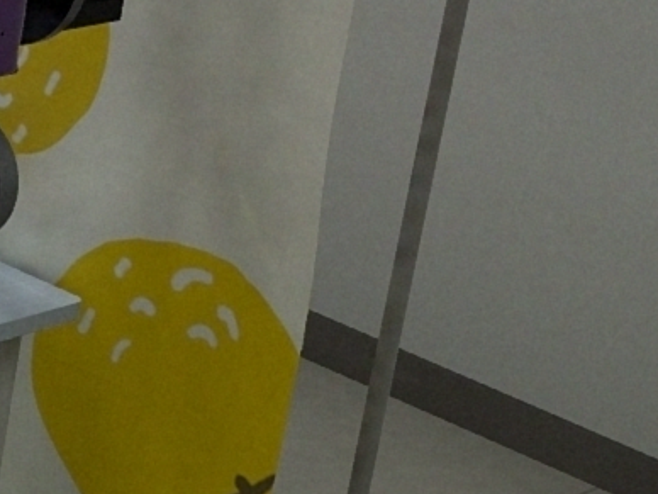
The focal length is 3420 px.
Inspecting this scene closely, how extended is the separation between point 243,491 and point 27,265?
1.113ft

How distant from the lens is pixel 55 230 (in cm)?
356.8

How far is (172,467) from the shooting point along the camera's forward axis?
3558 mm

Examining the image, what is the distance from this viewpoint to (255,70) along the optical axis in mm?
3396

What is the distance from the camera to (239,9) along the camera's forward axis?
3.397m

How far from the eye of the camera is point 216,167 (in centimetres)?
345.2

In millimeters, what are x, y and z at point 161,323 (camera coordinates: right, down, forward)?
(-172, 79, 3519)

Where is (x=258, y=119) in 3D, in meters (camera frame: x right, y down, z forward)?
(-0.070, -0.126, 3.400)

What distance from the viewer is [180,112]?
3.449 meters

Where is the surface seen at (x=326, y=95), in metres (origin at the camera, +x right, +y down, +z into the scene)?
(-0.003, -0.147, 3.350)

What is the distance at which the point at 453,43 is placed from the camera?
10.930 ft

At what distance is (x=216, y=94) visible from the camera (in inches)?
135.02

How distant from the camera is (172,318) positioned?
351.4 centimetres
